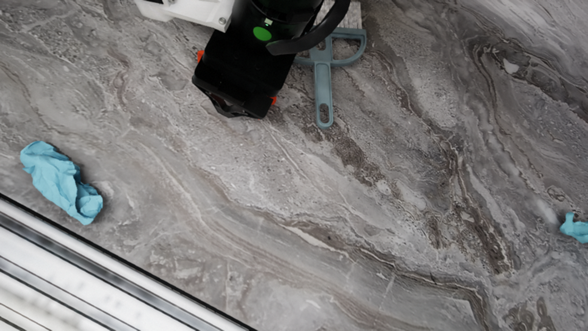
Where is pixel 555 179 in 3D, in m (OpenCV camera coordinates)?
(0.286, 0.015, 0.463)

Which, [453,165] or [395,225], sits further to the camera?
[453,165]

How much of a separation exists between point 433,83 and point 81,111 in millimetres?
371

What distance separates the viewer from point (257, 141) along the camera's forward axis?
0.422 meters

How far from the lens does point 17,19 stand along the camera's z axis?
0.424 m

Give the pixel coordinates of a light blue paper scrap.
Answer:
(58, 185)

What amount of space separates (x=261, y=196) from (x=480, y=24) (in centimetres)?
34.9

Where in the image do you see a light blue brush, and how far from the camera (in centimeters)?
[322,93], 44.5 centimeters

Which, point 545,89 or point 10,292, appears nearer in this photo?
point 10,292

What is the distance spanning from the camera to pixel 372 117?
452 mm

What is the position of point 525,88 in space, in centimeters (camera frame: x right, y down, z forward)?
(27.1, -9.0, 49.7)

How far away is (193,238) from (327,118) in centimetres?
18.0

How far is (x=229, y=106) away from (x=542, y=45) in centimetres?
39.9

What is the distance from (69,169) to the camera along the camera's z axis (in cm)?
36.5

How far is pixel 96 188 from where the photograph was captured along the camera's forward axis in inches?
15.11

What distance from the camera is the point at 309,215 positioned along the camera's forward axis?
40.6 centimetres

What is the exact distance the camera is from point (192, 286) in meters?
0.370

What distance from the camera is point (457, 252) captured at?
1.369 feet

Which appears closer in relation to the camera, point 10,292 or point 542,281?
point 10,292
